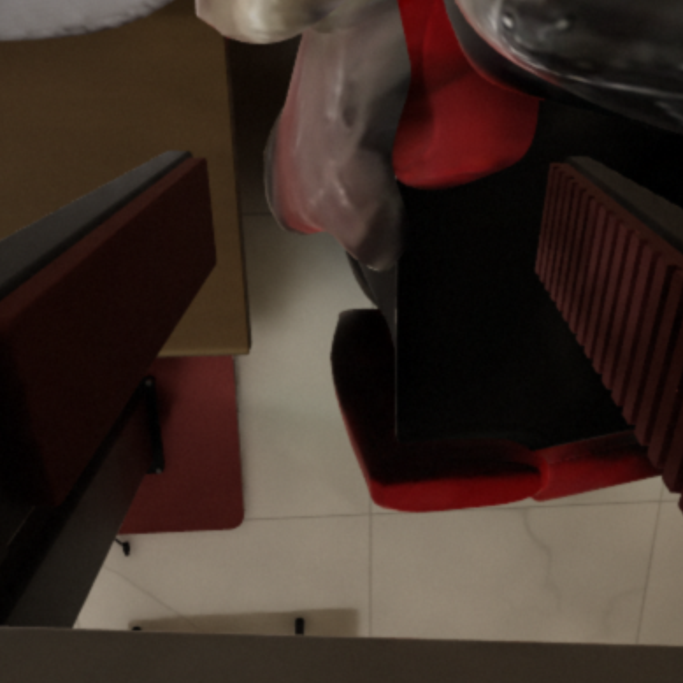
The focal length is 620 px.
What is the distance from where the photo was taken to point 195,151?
0.29 meters

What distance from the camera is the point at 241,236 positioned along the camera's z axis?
306mm

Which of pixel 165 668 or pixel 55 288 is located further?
pixel 55 288

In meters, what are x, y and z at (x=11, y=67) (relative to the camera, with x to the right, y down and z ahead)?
(-0.144, -0.120, 0.273)

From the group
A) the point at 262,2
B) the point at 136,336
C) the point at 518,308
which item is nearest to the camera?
the point at 136,336

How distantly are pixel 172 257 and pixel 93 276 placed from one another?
0.091 feet

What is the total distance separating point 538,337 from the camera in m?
0.32

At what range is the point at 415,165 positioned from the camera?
0.24 m

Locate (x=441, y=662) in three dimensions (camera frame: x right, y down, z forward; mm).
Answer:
(4, 13, 25)

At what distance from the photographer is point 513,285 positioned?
1.032ft

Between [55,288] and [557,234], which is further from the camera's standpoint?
[557,234]

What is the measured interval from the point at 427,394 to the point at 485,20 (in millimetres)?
202

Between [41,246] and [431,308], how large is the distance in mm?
257

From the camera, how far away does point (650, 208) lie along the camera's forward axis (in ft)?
0.27

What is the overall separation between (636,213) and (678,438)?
3.3 cm

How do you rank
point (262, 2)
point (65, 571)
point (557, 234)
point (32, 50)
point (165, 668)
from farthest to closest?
1. point (65, 571)
2. point (32, 50)
3. point (262, 2)
4. point (557, 234)
5. point (165, 668)

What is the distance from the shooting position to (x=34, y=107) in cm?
27.8

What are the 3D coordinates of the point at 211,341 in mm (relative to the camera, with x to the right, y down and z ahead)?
(-66, 0, 319)

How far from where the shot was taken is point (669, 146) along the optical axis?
256mm

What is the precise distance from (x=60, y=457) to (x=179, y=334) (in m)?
0.26

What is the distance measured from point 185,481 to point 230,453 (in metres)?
0.10

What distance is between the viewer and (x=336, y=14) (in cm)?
17.6

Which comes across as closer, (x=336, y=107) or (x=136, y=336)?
(x=136, y=336)
